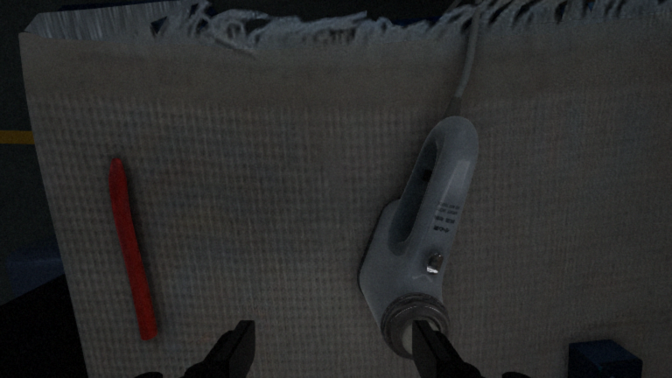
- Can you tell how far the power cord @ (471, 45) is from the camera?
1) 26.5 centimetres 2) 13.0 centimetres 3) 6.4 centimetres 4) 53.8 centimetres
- 1
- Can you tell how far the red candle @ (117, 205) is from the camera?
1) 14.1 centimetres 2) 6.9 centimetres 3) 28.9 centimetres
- 3
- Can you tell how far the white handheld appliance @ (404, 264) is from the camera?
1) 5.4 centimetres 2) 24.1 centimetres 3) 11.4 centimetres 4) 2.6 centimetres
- 2
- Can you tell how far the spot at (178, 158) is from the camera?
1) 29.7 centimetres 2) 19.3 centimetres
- 1
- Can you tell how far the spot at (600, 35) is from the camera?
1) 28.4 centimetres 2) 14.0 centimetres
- 1
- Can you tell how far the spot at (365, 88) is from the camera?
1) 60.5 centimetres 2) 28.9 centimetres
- 2
